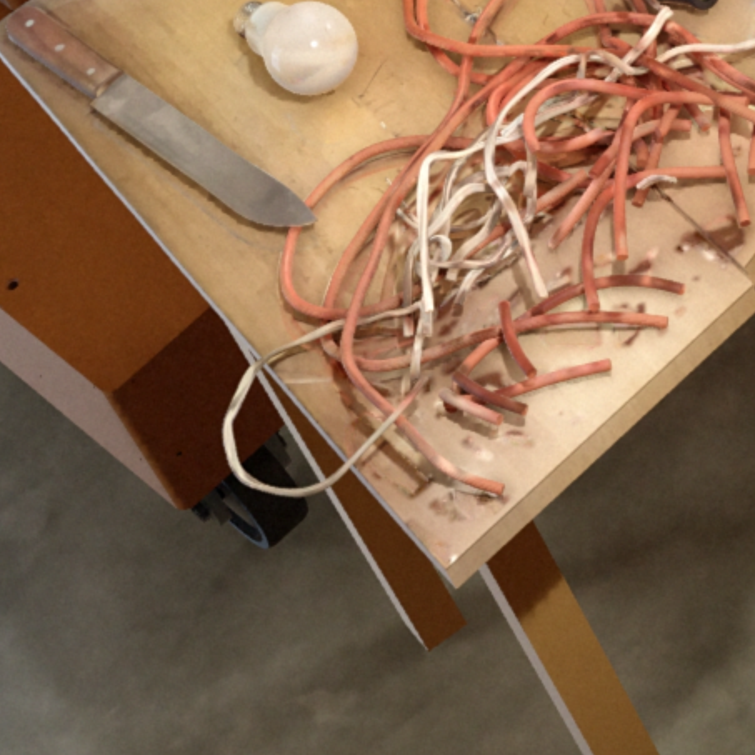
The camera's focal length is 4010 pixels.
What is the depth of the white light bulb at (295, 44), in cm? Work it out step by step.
Real size: about 5.6 cm
Edge pixels: (294, 93), (296, 3)
Size in pixels = sqrt((296 - 294)^2 + (93 - 3)^2) = 90 px
Distance from the camera = focal length * real size / size in pixels = 4010 * 5.6 / 90 = 249.5 cm
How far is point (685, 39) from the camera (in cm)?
243.2
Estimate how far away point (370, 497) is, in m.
3.055
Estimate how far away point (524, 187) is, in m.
2.395
